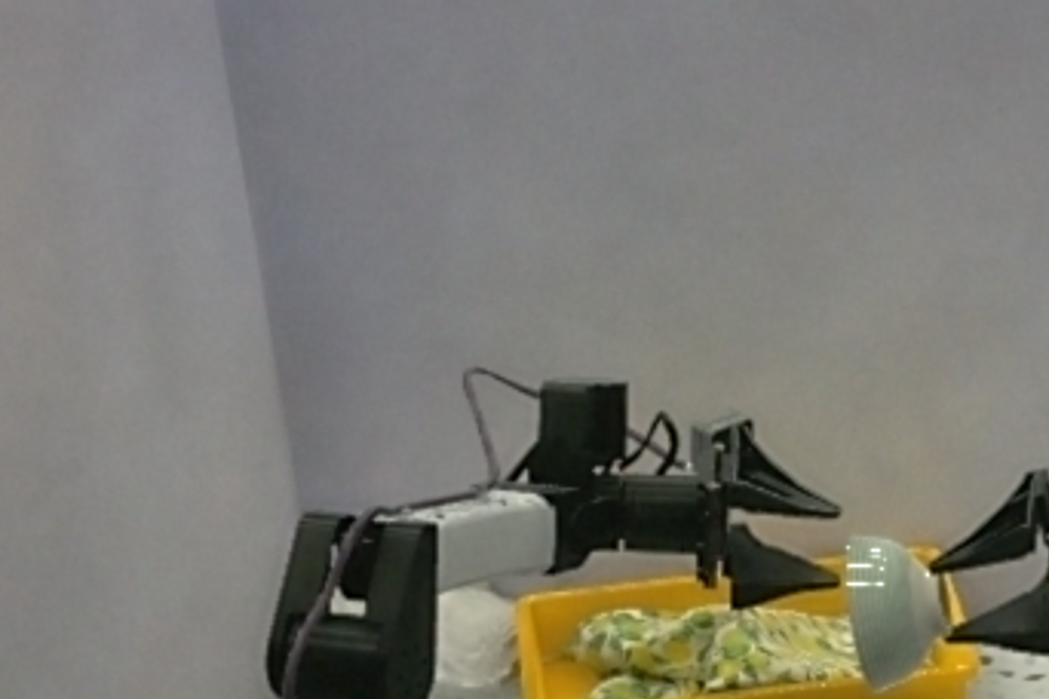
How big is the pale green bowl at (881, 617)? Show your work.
Actual size ≈ 9.8 cm
Edge pixels: (898, 545), (898, 683)
Size in the image = 683 − 545 = 138 px
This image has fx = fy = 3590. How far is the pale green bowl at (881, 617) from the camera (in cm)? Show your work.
Depth = focal length × actual size / size in the image = 3590 × 9.8 / 138 = 254.9 cm
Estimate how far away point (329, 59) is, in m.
2.978
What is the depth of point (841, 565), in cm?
312.9
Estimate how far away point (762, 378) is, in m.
3.073
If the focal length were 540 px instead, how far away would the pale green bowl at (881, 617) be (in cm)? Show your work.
Depth = focal length × actual size / size in the image = 540 × 9.8 / 138 = 38.3 cm
